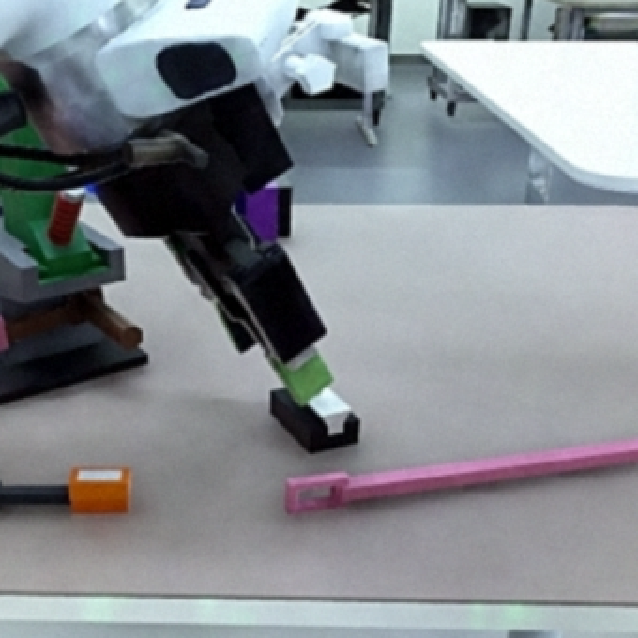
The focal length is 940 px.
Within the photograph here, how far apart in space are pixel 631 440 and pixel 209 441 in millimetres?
245

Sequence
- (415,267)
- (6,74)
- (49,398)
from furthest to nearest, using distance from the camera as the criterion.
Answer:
(415,267), (49,398), (6,74)

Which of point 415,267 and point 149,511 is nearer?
point 149,511

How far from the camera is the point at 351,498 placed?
0.486m

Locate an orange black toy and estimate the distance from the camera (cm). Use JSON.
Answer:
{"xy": [115, 481], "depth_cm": 46.5}

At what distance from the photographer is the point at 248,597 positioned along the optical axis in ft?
1.387

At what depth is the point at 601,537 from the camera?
480 millimetres

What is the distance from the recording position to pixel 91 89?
0.384m

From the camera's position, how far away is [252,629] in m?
1.668

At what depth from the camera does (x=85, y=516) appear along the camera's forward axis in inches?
18.42

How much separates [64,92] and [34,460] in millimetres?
222

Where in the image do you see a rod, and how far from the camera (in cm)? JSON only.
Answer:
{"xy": [584, 456], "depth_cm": 52.9}

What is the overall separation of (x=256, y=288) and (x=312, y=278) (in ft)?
1.194

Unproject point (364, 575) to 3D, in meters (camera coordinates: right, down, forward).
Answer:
(0.021, 0.120, 0.441)

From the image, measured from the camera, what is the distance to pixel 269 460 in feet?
1.728

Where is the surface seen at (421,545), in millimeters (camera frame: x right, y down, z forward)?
(49, 111, 465)

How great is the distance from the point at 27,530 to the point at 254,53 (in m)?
0.255

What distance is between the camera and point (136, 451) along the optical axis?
528mm

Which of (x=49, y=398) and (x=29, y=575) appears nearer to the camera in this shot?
(x=29, y=575)

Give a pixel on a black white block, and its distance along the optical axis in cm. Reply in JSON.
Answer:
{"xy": [333, 415], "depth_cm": 53.1}
